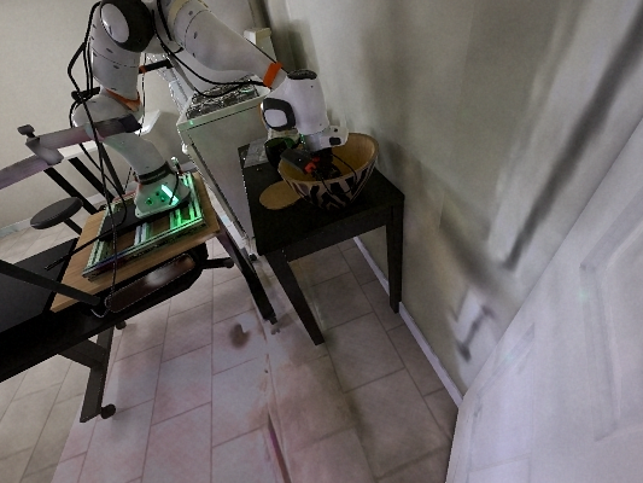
How far does the point at (544,159) lie from the point of view of this shot (millimeters)?
~353 millimeters
what depth is the point at (188,152) at
(in millimeters)
~1459 millimeters
How far is the point at (373,361) from where the picture was taken (millimeters)?
~1168 millimeters
Please tell me the depth of the point at (404,129) as seen from the camera. (in millimeters)
~662 millimeters
How far would I have to move to get from the point at (48,140) to the point at (404,129) in a straight line (millimeters)?
~743 millimeters
How much distance separates the camera from the point at (48,140) (millimeters)?
~429 millimeters
From the point at (188,152), how far is the point at (240,9) (millimeters)?
~1124 millimeters
